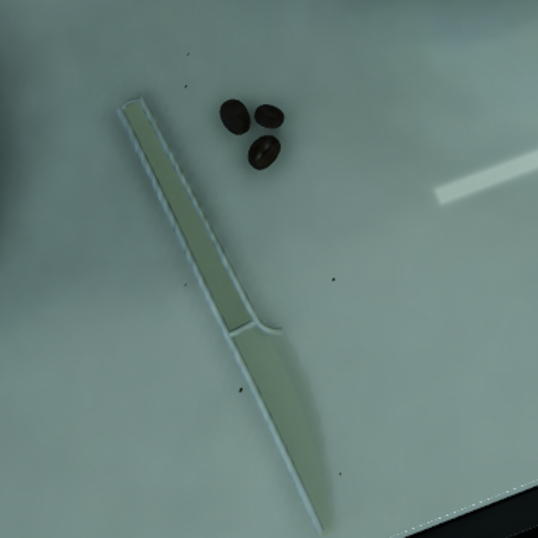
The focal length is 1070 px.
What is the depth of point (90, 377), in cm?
33.7
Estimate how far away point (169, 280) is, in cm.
34.2
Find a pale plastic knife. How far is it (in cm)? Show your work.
Location: (250, 335)
Opposite edges: (140, 97), (332, 499)
Size in pixels = √((332 - 140)² + (499 - 97)²) = 445 px
True size ≈ 14.0 cm
Depth = focal length · true size / size in pixels = 1070 · 14.0 / 445 = 33.7 cm
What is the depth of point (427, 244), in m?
0.341
